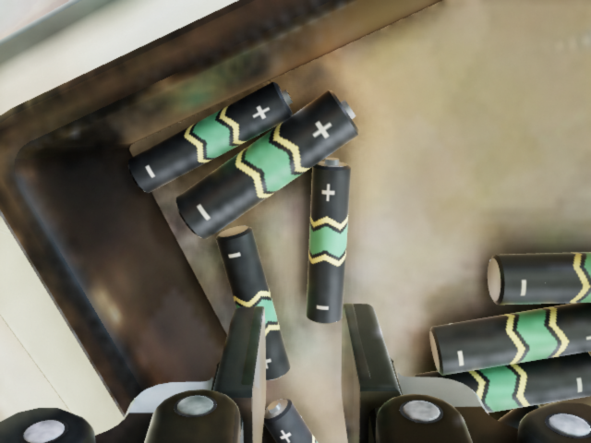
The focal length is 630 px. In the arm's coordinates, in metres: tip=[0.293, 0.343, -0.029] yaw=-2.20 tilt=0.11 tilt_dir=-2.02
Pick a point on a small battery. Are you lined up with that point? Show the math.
Small battery: pixel (322, 224)
Where the gripper would land: (284, 284)
Offset right in the image ≈ 0.009 m
Offset up in the image ≈ 0.020 m
Image right, in the arm's axes = (cos(yaw), sin(yaw)) = (cos(-2.20), sin(-2.20)) = (-0.589, -0.808)
Image up, in the arm's axes = (-sin(yaw), cos(yaw)) = (0.808, -0.589)
Move = offset right × image right + offset up × image up = 0.009 × (-0.589, -0.808) + 0.020 × (0.808, -0.589) = (0.011, -0.019) m
Goal = tip + move = (0.293, 0.343) + (0.011, -0.019) = (0.304, 0.324) m
Length of the move = √(0.011² + (-0.019)²) = 0.022 m
Lined up (within 0.02 m)? 0.022 ≥ 0.02, so no
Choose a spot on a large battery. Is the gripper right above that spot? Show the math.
Large battery: pixel (233, 200)
Where the gripper would land: (284, 284)
Offset right in the image ≈ -0.014 m
Offset up in the image ≈ 0.027 m
Image right, in the arm's axes = (cos(yaw), sin(yaw)) = (cos(-2.20), sin(-2.20)) = (-0.589, -0.808)
Image up, in the arm's axes = (-sin(yaw), cos(yaw)) = (0.808, -0.589)
Move = offset right × image right + offset up × image up = -0.014 × (-0.589, -0.808) + 0.027 × (0.808, -0.589) = (0.030, -0.005) m
Goal = tip + move = (0.293, 0.343) + (0.030, -0.005) = (0.323, 0.338) m
Length of the move = √(0.030² + (-0.005)²) = 0.030 m
Lined up (within 0.02 m)? 0.030 ≥ 0.02, so no
